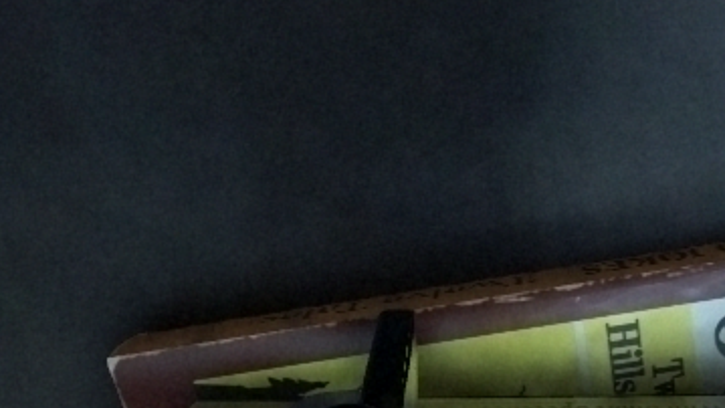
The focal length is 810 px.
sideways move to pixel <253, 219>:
7.8 centimeters left
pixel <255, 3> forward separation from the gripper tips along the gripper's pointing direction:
0.7 centimeters
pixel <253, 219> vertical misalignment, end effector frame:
2.1 centimeters up
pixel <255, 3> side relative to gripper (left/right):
Left
